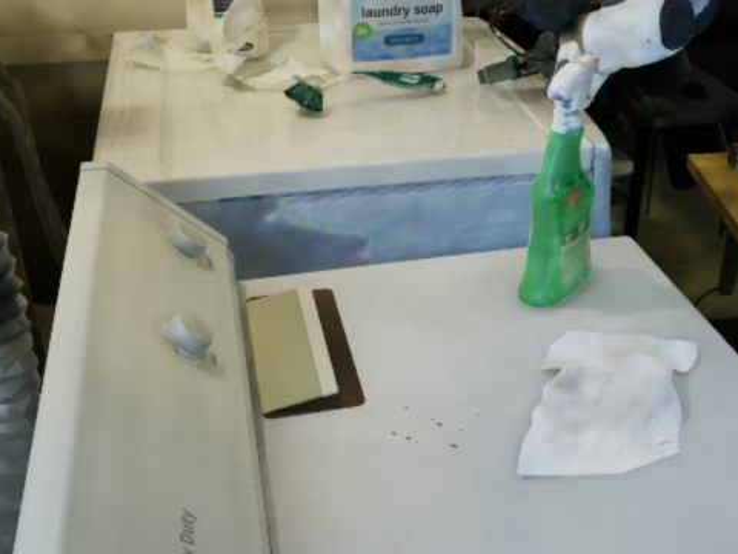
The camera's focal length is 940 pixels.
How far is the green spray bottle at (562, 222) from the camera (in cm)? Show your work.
True size ≈ 19.3 cm
Endpoints: (552, 304), (574, 134)
Size in the image = sqrt((574 - 552)^2 + (304 - 134)^2) = 171 px
Depth = focal length * true size / size in the image = 940 * 19.3 / 171 = 106.1 cm
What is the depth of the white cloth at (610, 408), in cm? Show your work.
True size ≈ 13.2 cm
Endpoints: (542, 398), (681, 419)
Size in the image = sqrt((681 - 542)^2 + (419 - 398)^2) = 141 px
Depth = focal length * true size / size in the image = 940 * 13.2 / 141 = 88.0 cm
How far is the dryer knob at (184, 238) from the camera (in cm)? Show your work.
True size ≈ 3.8 cm
Endpoints: (172, 229), (203, 252)
Size in the image = sqrt((203 - 172)^2 + (252 - 229)^2) = 39 px
Depth = focal length * true size / size in the image = 940 * 3.8 / 39 = 91.6 cm
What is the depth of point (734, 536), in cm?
76.7
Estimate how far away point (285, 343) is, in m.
0.980
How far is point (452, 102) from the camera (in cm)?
140.4
